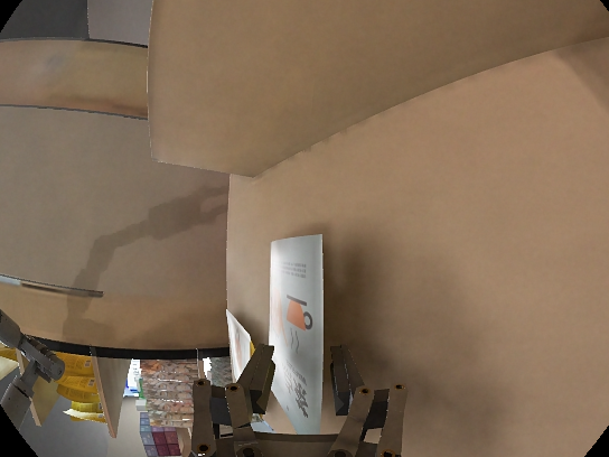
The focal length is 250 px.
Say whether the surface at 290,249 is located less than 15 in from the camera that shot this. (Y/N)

Y

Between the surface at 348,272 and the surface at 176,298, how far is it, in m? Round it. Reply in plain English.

The actual distance between the surface at 176,298 and the surface at 348,272 is close to 0.72 m.

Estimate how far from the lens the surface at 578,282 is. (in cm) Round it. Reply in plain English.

The surface at 578,282 appears at a camera distance of 6 cm.

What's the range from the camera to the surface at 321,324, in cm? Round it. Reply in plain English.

The distance from the camera to the surface at 321,324 is 15 cm.

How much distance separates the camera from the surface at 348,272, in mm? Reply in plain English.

The surface at 348,272 lies at roughly 205 mm from the camera.

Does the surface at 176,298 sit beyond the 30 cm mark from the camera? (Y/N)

Y

